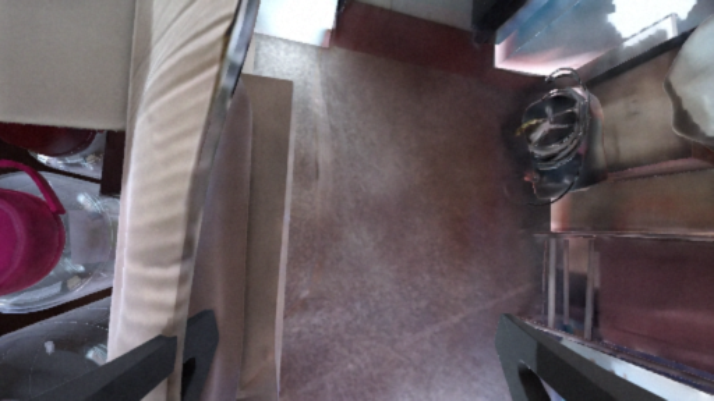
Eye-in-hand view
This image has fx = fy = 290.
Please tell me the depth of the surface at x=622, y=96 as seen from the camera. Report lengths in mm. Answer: 1127 mm.
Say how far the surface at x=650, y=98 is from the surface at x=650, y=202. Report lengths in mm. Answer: 382 mm.
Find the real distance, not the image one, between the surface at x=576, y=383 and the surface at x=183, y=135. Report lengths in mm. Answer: 124 mm.
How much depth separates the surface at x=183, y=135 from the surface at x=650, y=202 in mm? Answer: 902 mm.
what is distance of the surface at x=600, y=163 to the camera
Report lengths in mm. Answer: 1193 mm.
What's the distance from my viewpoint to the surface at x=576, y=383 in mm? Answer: 67 mm.
